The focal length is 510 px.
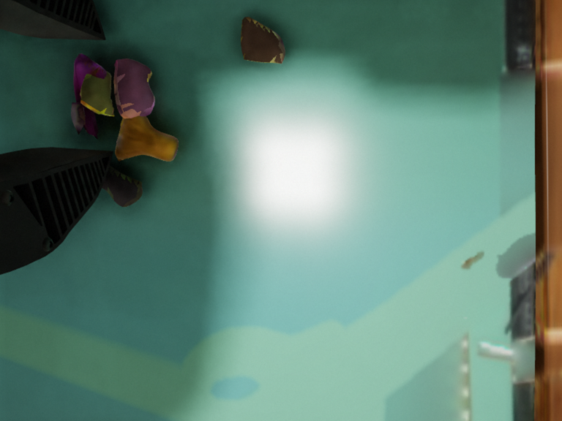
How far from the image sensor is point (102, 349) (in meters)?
0.192

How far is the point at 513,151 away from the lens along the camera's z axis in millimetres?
159

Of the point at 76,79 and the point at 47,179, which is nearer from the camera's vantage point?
the point at 47,179

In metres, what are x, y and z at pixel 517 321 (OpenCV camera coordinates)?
(0.079, 0.037, 0.169)

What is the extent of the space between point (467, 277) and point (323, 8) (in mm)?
99

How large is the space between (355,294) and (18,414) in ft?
0.471

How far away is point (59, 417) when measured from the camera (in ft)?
0.657

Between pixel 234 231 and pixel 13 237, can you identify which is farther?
pixel 234 231

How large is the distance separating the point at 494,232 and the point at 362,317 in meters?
0.052

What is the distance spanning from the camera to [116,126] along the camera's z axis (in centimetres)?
17.5

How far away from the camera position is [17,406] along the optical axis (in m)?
0.202

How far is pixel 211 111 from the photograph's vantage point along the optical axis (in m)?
0.170

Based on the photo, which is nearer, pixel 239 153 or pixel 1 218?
pixel 1 218

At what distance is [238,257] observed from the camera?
17.8cm

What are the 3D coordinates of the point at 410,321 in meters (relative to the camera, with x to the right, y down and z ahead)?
(0.044, 0.038, 0.174)

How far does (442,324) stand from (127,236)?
0.115m

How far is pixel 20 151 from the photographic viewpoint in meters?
0.163
